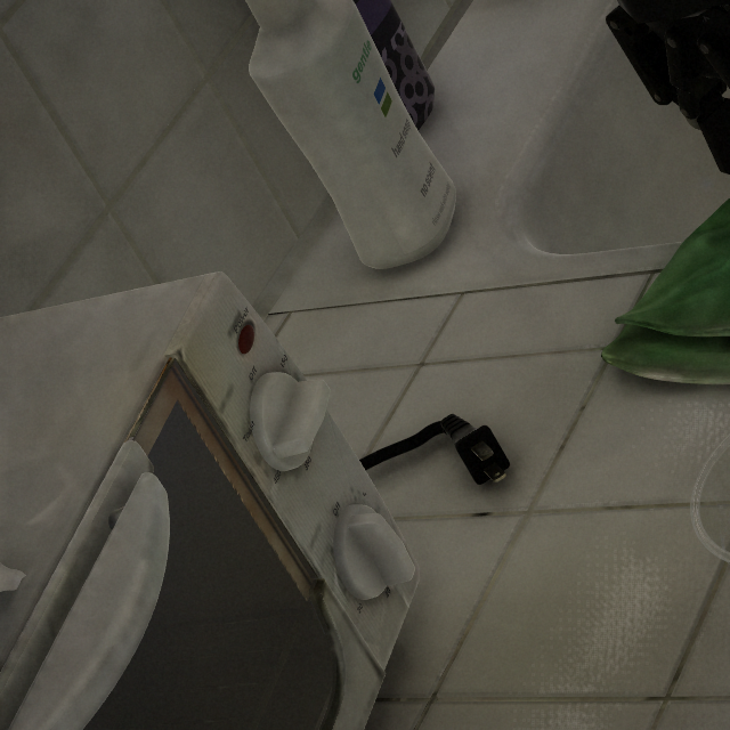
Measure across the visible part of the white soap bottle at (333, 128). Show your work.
Actual size: about 6.2 cm
Edge pixels: (299, 148), (398, 94)
Apparent size = sqrt((398 - 299)^2 + (148 - 94)^2) = 113 px
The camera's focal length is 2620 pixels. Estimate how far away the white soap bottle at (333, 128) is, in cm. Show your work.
Distance = focal length * actual size / apparent size = 2620 * 6.2 / 113 = 143.8 cm
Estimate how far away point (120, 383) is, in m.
1.000
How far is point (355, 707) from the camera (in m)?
1.061
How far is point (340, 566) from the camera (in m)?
1.071
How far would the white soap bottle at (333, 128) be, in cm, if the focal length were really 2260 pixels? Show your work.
Distance = focal length * actual size / apparent size = 2260 * 6.2 / 113 = 124.0 cm
